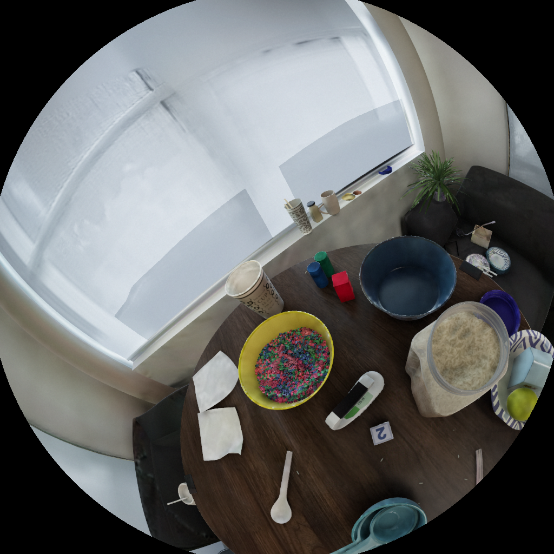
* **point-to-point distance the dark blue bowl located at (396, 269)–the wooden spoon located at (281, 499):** 18.8 in.
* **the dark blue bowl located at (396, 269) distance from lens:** 14.1 in.
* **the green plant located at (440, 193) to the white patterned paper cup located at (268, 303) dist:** 50.3 in.
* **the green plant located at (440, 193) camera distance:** 34.3 in.
